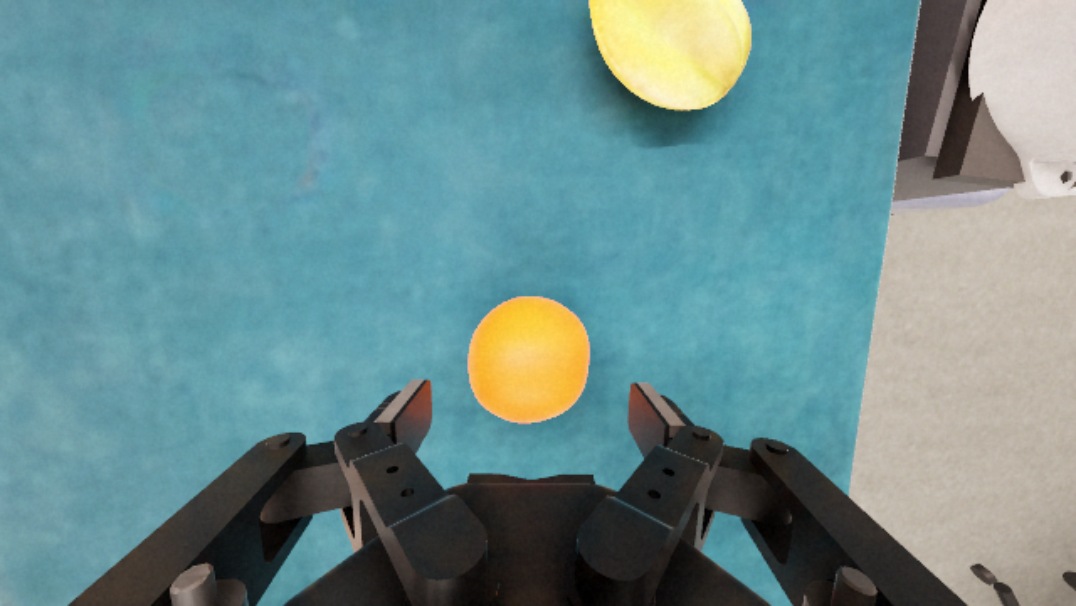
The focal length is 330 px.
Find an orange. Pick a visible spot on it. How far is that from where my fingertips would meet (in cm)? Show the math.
Where the fingertips would meet: at (530, 397), depth ≈ 14.9 cm
Orange: at (520, 359), depth ≈ 17.1 cm
Forward = object depth - fingertip depth = 17.1 - 14.9 = 2.2 cm
Right of the fingertips ≈ -0.6 cm
Down from the fingertips ≈ -1.3 cm
Total distance = sqrt(forward^2 + right^2 + down^2) = sqrt(2.2^2 + (-0.6)^2 + (-1.3)^2) = 2.6 cm
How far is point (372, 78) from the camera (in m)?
0.214
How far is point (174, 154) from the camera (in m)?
0.219
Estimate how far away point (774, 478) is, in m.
0.083
